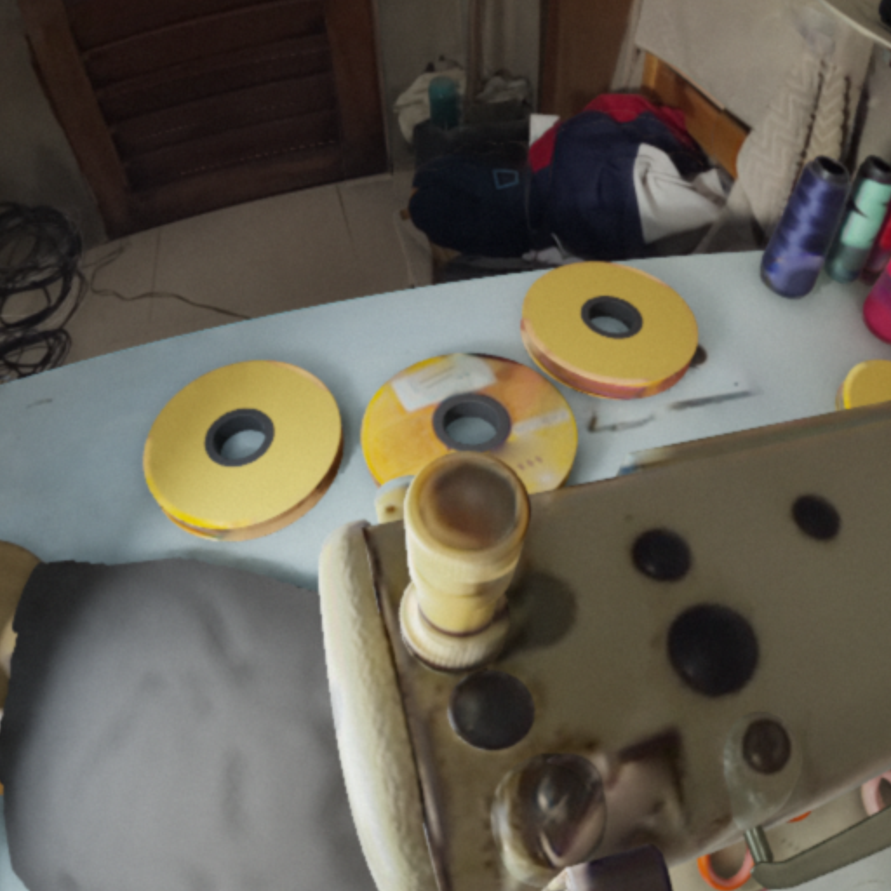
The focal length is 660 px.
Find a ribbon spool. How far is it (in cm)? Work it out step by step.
Position in the image: (188, 423)
Opposite edges: (153, 496), (337, 404)
Apparent span = sqrt((337 - 153)^2 + (496 - 404)^2) = 206 px
Actual span: about 11.9 cm
Depth = focal length * actual span / apparent span = 660 * 11.9 / 206 = 38.1 cm
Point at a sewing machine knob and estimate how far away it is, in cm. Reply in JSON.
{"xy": [455, 566], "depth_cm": 6.9}
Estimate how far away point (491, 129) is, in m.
1.55
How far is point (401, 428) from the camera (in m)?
0.36
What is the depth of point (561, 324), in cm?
40.6
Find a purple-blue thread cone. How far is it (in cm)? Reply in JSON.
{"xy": [797, 237], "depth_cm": 39.8}
